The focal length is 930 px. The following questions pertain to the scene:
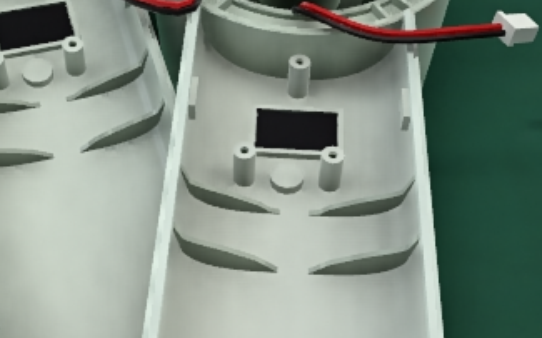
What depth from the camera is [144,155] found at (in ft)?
0.582

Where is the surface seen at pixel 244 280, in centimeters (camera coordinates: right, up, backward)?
(-0.4, -1.8, -14.9)

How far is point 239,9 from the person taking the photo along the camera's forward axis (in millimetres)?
180

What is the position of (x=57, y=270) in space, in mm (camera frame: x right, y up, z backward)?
(-38, -18, -165)

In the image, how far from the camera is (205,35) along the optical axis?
0.594 feet

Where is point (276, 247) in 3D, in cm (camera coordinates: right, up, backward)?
(0.1, -1.3, -15.4)

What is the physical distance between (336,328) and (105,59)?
78mm

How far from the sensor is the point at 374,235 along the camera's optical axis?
0.155 m

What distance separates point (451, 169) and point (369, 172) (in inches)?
1.50

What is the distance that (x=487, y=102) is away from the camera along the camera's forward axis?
0.691 feet

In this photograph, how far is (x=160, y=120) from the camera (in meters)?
0.177

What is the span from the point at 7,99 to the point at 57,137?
0.52 inches

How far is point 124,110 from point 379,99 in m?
0.049

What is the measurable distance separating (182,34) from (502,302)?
3.20 inches

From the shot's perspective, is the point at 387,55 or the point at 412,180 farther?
the point at 387,55

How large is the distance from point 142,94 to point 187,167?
3.1 centimetres

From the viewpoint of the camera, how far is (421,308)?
137 mm

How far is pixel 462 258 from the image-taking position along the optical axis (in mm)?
181

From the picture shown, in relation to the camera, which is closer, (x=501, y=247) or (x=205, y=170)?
(x=205, y=170)

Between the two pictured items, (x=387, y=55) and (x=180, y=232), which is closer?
(x=180, y=232)

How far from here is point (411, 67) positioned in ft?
0.542
